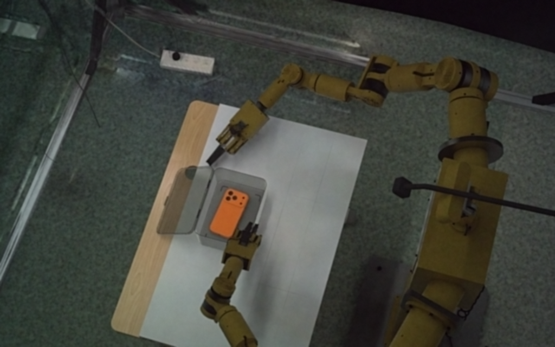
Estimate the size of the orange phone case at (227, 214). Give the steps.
True span ≈ 15.3 cm
Edges: (219, 234), (238, 191)
Span in the image = √((238 − 219)² + (234 − 191)²) = 47 px
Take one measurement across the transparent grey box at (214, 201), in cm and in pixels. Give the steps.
True span ≈ 24.6 cm
Edges: (203, 245), (223, 168)
Span in the image = √((223 − 203)² + (245 − 168)²) = 80 px
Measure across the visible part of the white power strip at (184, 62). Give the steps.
True span ≈ 21.6 cm
Edges: (161, 58), (214, 67)
Span in the image = √((214 − 161)² + (67 − 58)²) = 54 px
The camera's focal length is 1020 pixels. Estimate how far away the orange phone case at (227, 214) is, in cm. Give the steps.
Distance = focal length × true span ÷ span in the image = 1020 × 15.3 ÷ 47 = 332.0 cm
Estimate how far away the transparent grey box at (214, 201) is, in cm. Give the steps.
Distance = focal length × true span ÷ span in the image = 1020 × 24.6 ÷ 80 = 313.6 cm
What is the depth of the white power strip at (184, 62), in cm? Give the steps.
Distance = focal length × true span ÷ span in the image = 1020 × 21.6 ÷ 54 = 408.0 cm
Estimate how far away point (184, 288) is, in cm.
309.1
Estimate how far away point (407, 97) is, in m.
4.018
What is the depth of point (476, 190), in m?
2.452
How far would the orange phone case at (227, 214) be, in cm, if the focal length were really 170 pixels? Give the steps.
Distance = focal length × true span ÷ span in the image = 170 × 15.3 ÷ 47 = 55.3 cm
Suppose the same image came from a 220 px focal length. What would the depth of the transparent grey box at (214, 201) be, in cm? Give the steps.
Distance = focal length × true span ÷ span in the image = 220 × 24.6 ÷ 80 = 67.7 cm
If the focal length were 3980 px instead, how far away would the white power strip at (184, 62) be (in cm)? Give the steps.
Distance = focal length × true span ÷ span in the image = 3980 × 21.6 ÷ 54 = 1592.0 cm
